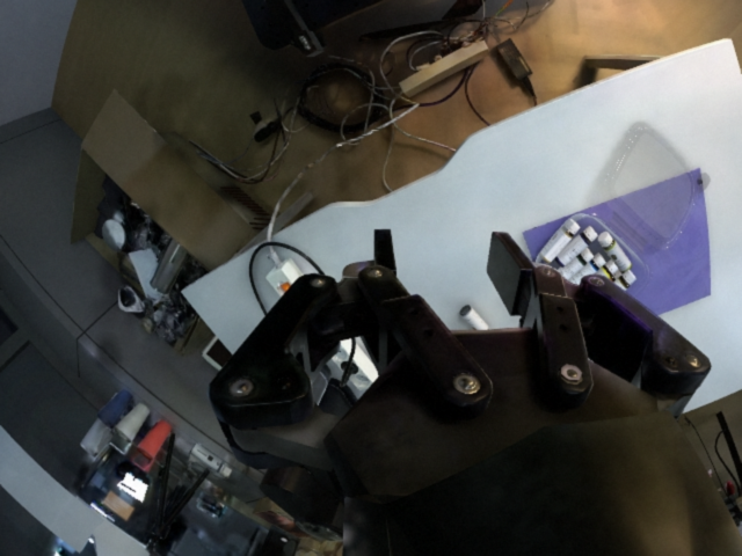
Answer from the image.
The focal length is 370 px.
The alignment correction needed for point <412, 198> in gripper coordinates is 34 millimeters right and 104 millimeters down.
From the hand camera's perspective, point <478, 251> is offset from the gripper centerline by 184 millimeters down.
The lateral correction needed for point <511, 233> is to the right.
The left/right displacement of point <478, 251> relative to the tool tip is 144 millimeters right.
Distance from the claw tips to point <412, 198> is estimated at 416 millimeters.
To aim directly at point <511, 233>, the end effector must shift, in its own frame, down.
